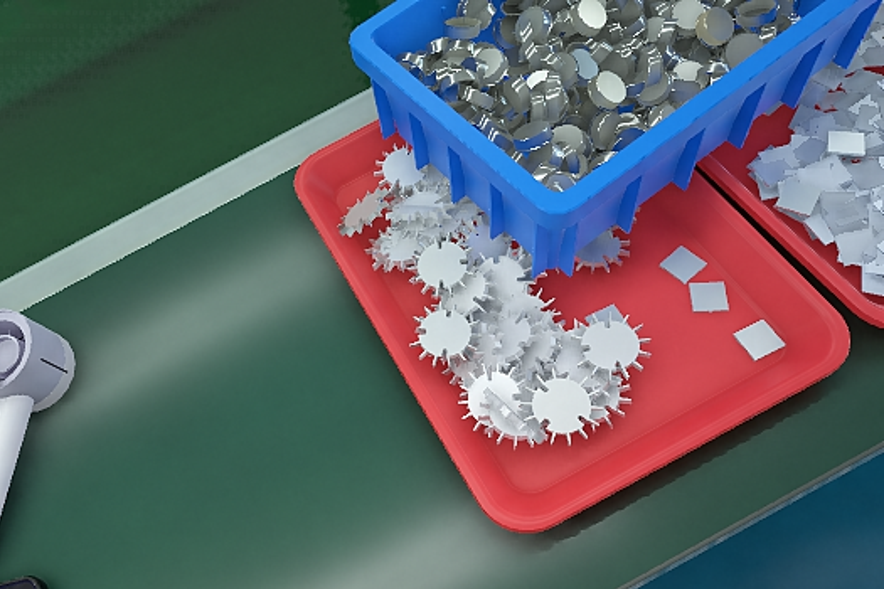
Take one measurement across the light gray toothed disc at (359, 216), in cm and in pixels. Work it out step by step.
Physical span ≈ 4.7 cm
Endpoints: (340, 233), (388, 192)
Apparent span = √((388 − 340)² + (233 − 192)²) = 63 px
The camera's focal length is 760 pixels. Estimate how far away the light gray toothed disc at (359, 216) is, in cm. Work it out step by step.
Distance = focal length × physical span ÷ apparent span = 760 × 4.7 ÷ 63 = 56.7 cm
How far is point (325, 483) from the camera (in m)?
0.495
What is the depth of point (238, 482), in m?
0.509
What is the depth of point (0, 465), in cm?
52.1
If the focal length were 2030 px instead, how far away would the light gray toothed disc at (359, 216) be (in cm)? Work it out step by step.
Distance = focal length × physical span ÷ apparent span = 2030 × 4.7 ÷ 63 = 151.4 cm
